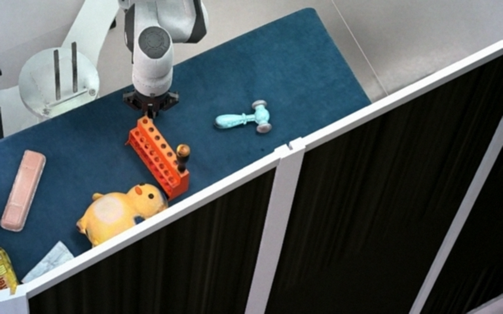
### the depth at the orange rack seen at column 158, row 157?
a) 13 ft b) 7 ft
a

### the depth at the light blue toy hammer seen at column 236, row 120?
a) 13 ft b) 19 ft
a

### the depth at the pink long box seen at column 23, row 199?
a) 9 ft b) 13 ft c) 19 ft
b

